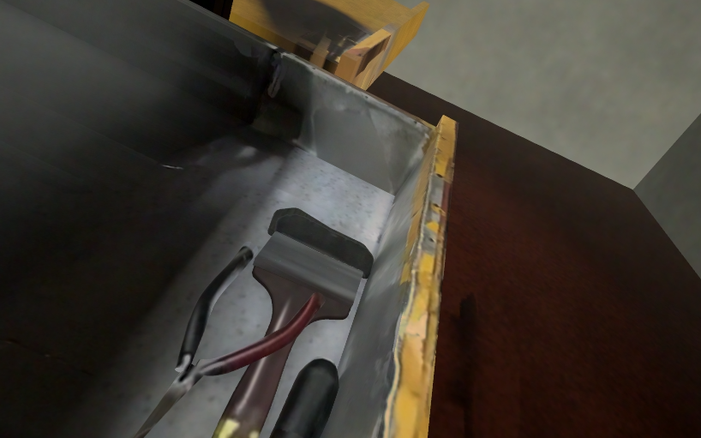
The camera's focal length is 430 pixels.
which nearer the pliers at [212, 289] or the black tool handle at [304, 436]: the black tool handle
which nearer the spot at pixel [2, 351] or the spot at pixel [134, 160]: the spot at pixel [2, 351]
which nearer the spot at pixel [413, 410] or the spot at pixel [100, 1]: the spot at pixel [413, 410]
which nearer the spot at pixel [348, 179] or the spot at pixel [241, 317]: the spot at pixel [241, 317]
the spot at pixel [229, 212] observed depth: 12 inches
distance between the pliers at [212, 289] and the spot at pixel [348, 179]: 8 inches
